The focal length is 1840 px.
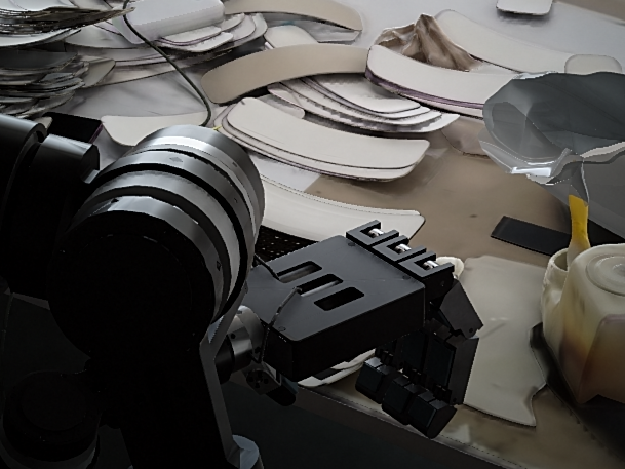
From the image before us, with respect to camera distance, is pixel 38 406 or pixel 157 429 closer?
pixel 157 429

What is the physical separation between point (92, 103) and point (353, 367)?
0.615 metres

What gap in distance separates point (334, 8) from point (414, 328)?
118.0 cm

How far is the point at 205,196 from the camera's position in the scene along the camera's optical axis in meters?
1.016

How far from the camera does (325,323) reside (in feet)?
4.174

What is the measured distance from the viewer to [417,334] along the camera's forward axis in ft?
4.608

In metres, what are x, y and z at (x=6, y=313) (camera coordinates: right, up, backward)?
(-0.323, -0.084, -1.944)

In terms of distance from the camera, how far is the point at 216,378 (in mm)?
1015

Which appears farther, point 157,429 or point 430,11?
point 430,11

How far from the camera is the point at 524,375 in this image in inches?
72.59

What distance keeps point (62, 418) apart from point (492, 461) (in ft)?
2.131

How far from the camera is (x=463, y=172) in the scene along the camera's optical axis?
2.154 meters

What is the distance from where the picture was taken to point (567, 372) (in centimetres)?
182.6

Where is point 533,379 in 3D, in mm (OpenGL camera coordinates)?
(221, -145, -1839)

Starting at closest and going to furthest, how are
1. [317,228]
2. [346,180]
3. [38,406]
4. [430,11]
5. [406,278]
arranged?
[38,406], [406,278], [317,228], [346,180], [430,11]

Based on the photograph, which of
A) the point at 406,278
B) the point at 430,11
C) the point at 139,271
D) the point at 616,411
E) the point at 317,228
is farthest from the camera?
the point at 430,11

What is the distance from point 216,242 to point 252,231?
49 millimetres

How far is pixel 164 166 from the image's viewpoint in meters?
1.021

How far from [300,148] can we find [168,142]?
3.630ft

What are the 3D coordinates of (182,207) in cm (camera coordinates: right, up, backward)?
(-7.1, 1.5, -100.1)

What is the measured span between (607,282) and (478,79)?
0.599 meters

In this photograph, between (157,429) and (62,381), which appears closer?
(157,429)

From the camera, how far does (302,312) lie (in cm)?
128.6
